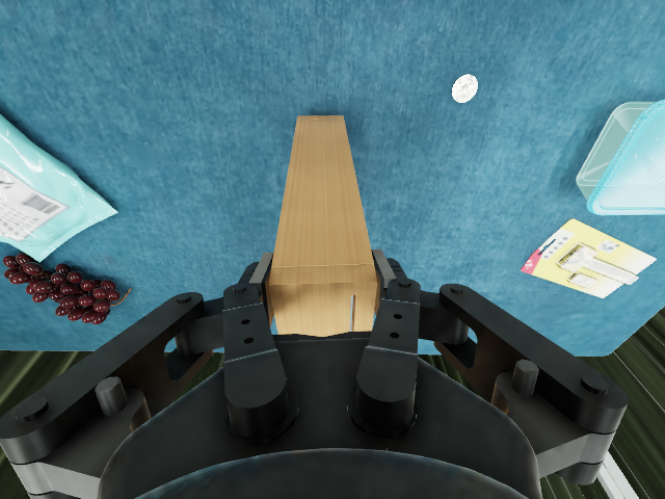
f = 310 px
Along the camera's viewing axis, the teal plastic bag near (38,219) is 0.361 metres out.
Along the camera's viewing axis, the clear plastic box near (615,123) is 0.324 metres out.
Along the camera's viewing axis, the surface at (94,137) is 0.333 metres out.
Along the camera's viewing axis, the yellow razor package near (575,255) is 0.444 metres out.
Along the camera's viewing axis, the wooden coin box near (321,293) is 0.133 metres out.
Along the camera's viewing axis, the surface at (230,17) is 0.272 metres out.
